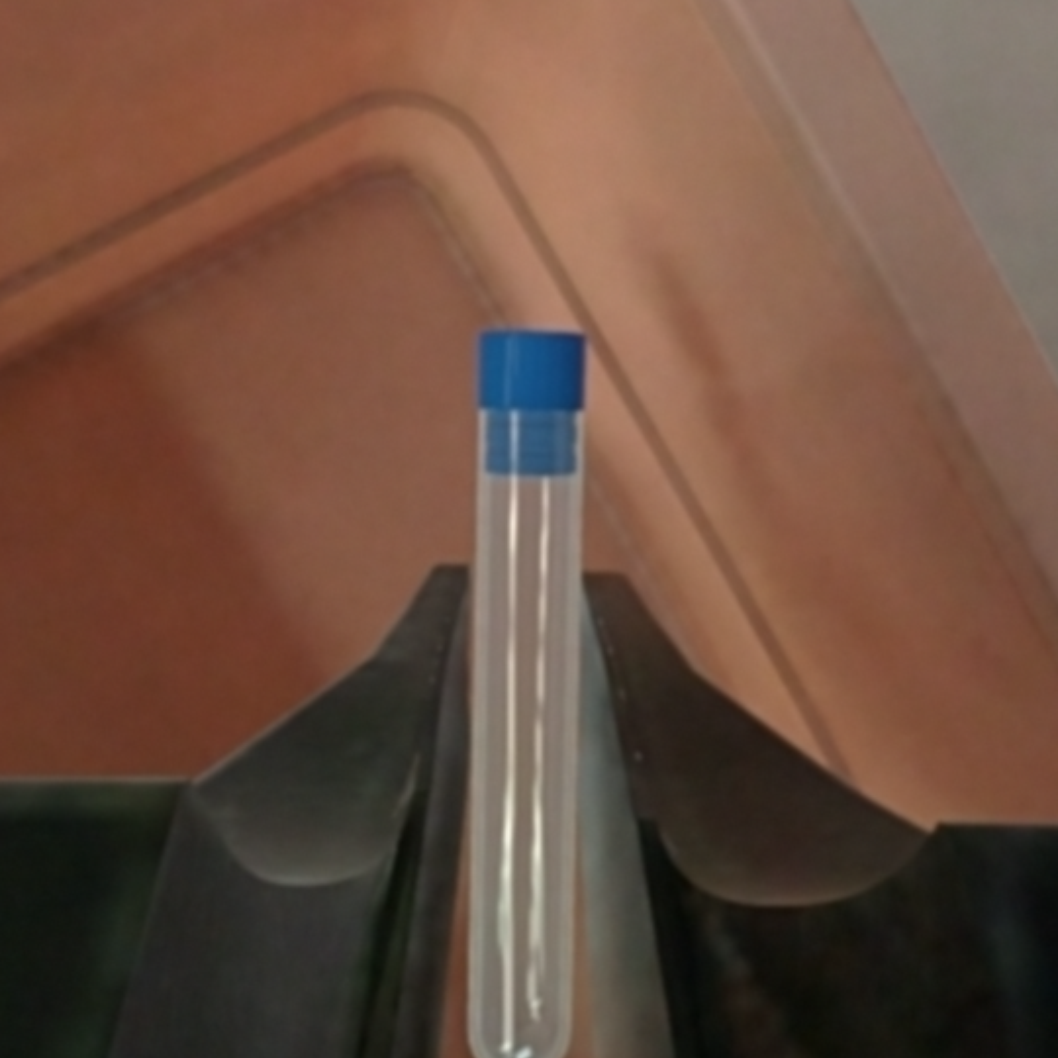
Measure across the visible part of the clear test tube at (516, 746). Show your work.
Physical size ≈ 1.2 cm
Opposite edges: (474, 746), (575, 747)
Size in pixels = √((575 − 474)² + (747 − 746)²) = 101 px
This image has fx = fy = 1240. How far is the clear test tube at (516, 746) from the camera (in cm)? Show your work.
Depth = focal length × physical size ÷ size in pixels = 1240 × 1.2 ÷ 101 = 14.7 cm
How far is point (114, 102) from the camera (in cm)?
15.2
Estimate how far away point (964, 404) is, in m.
0.118
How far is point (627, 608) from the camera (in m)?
0.127
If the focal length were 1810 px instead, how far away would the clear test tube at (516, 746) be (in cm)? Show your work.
Depth = focal length × physical size ÷ size in pixels = 1810 × 1.2 ÷ 101 = 21.5 cm
